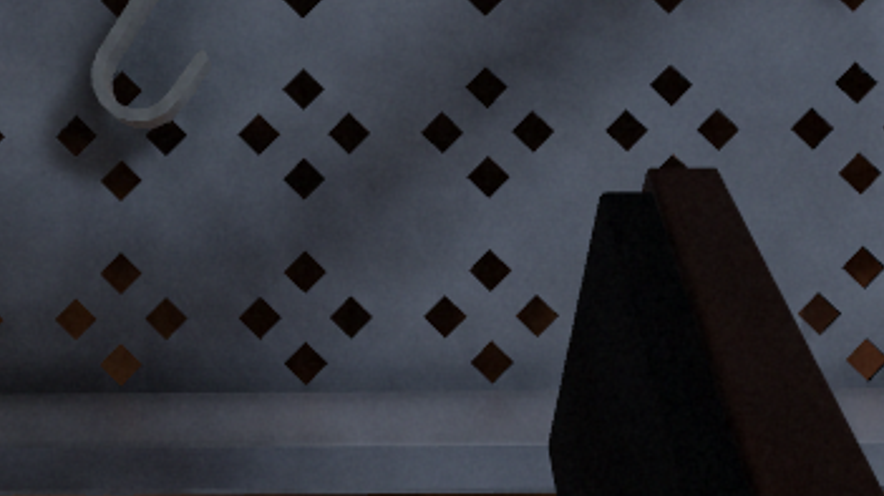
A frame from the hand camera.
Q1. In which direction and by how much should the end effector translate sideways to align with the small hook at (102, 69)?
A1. Left by 0.02 metres

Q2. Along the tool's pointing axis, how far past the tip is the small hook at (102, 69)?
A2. 0.10 metres

